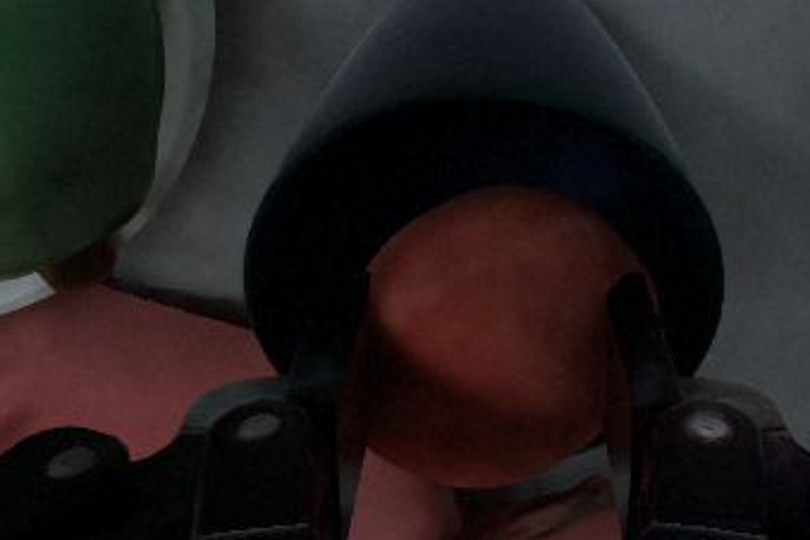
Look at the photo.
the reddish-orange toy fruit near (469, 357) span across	34 mm
